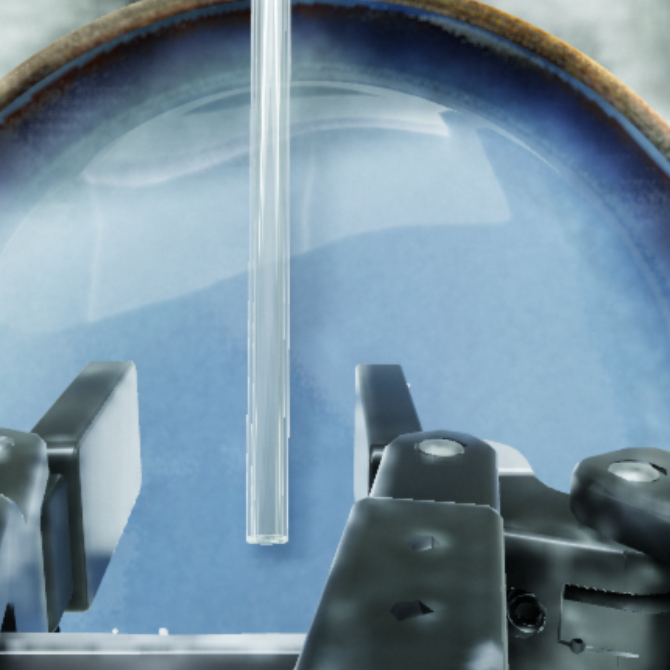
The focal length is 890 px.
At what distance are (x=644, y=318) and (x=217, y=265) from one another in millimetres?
106

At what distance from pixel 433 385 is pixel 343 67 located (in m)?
0.087

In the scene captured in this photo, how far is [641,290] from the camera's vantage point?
0.222 m

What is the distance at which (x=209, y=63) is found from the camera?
0.758ft

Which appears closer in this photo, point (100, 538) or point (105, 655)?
point (105, 655)

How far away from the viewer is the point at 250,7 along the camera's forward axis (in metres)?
0.228

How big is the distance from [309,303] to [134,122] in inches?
2.62

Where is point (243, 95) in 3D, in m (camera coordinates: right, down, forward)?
(-0.024, -0.062, 0.232)

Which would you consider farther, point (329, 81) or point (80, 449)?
point (329, 81)

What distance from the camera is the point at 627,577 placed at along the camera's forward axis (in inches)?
3.34

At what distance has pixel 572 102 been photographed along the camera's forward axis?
226 mm

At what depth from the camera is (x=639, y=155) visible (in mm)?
222

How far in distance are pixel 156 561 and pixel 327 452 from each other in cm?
4.7

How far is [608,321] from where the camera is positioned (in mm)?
219

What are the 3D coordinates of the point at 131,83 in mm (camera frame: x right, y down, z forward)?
(-52, -65, 228)

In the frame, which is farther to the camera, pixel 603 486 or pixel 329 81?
pixel 329 81

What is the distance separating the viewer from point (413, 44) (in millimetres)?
231
